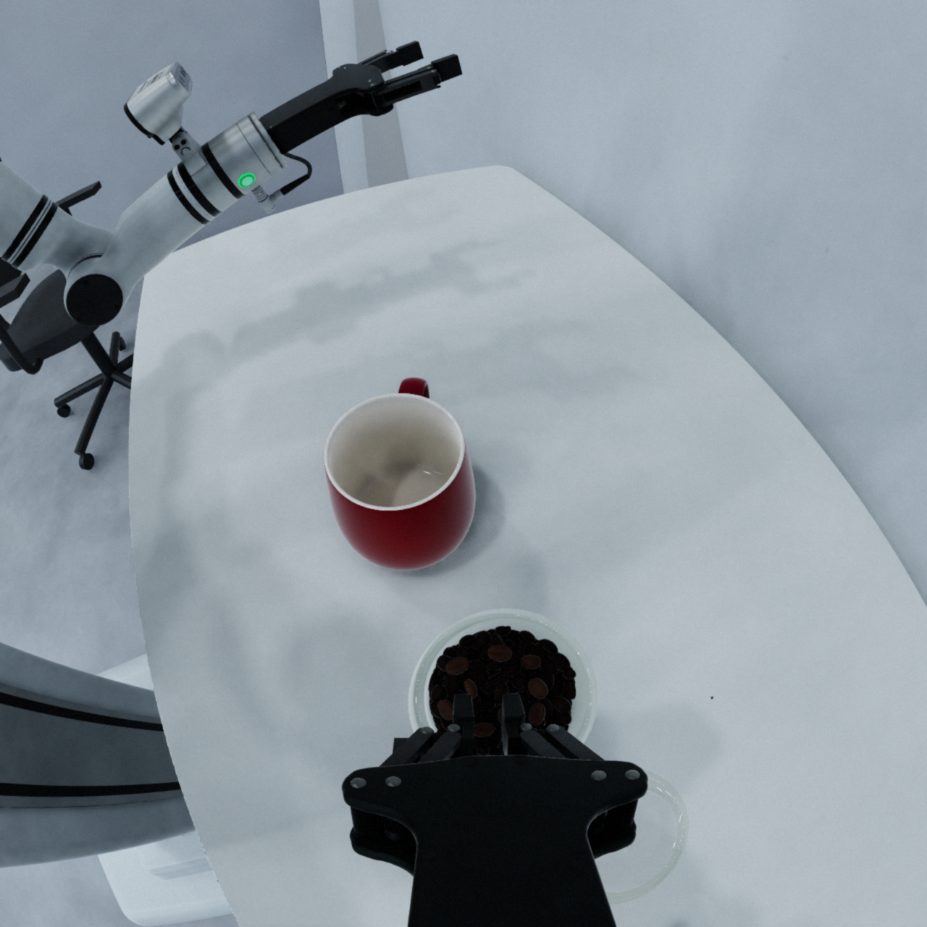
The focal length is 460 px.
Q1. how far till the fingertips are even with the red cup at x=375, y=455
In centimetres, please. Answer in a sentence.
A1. Projected onto the approach axis, the distance from the fingertips to the red cup at x=375, y=455 comes to 14.4 cm.

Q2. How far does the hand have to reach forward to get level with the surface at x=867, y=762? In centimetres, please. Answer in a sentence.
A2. For the fingertips to be even with the surface at x=867, y=762, the arm must advance 2.6 cm.

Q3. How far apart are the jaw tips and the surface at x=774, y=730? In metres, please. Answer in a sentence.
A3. Measured at the fingertips, my distance to the surface at x=774, y=730 is 0.224 m.

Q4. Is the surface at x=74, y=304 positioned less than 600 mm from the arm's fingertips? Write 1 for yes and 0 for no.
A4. 1

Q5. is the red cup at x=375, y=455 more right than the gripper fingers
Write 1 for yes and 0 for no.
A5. 0

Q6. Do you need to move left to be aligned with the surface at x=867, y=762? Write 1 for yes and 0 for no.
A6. 0

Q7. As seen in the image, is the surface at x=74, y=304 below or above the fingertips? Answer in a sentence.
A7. In the image, the surface at x=74, y=304 is above the fingertips.

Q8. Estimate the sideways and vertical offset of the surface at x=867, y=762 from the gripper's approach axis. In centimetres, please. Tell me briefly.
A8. Move 29.7 cm right and 12.3 cm down.

